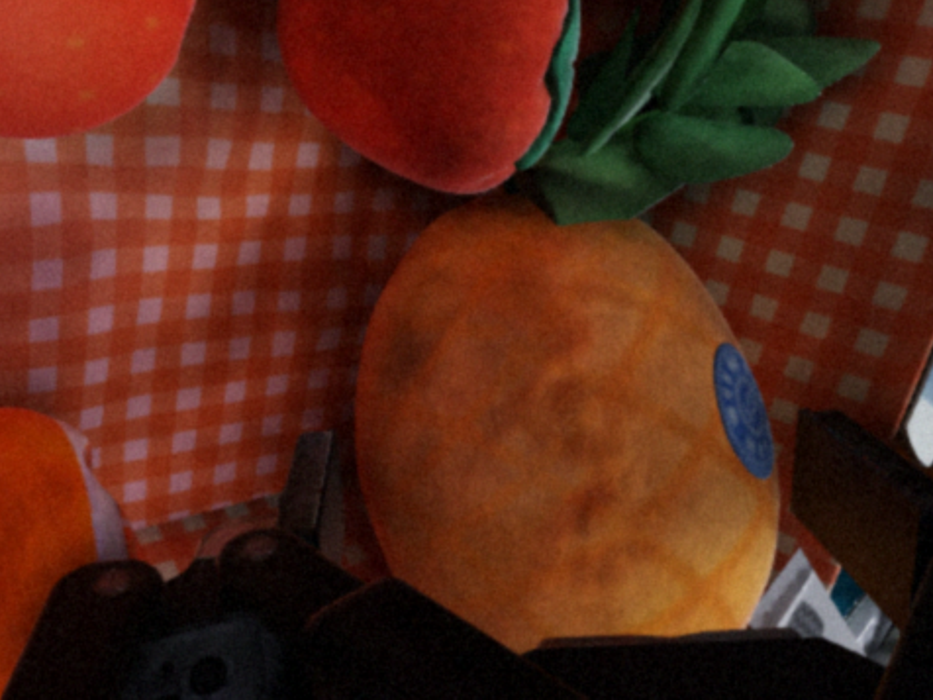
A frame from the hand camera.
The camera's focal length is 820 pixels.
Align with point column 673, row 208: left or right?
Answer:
Going by the photo, right.
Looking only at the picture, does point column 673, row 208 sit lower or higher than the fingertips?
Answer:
In the picture, point column 673, row 208 appears higher than the fingertips.
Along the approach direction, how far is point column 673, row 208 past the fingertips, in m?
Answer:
0.032 m ahead.
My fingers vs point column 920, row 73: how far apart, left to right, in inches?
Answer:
That's 2.6 in right.
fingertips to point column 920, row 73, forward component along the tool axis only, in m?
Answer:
Point column 920, row 73: 0.006 m.
